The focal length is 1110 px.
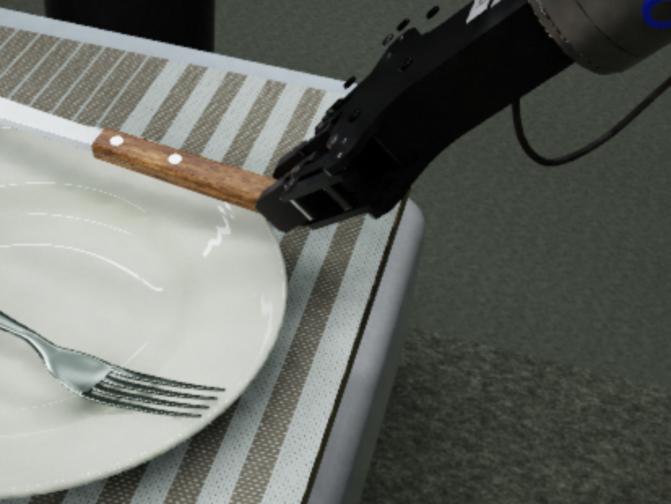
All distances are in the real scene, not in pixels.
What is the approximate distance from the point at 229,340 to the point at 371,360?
0.627 meters

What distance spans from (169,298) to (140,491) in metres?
0.096

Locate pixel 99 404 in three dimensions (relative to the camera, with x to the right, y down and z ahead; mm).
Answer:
(-90, 58, 427)

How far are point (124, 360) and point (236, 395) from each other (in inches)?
2.60

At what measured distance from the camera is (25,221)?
0.504 meters

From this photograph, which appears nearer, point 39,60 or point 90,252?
point 90,252

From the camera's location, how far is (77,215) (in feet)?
1.663

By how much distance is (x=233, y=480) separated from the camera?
1.356 feet

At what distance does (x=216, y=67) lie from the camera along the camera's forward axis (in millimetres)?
639

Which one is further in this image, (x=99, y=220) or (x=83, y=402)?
(x=99, y=220)

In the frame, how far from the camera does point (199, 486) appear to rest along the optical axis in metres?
0.410

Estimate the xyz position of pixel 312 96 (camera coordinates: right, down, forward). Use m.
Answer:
(-0.013, -0.086, 0.619)

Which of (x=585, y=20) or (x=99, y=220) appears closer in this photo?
(x=585, y=20)

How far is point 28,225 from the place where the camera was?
50.4 cm

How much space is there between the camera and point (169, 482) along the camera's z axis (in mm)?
410

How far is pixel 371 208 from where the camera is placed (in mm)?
384

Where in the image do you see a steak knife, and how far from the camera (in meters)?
[195, 168], 0.461 meters

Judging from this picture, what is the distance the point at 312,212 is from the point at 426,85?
0.071 metres
